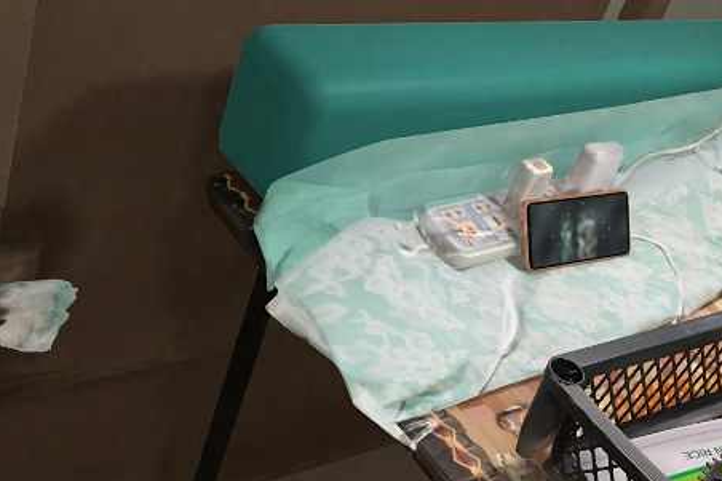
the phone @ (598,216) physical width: 0.08 m
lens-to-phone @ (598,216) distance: 1.35 m
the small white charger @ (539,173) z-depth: 1.28 m
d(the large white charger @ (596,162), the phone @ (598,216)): 0.06 m
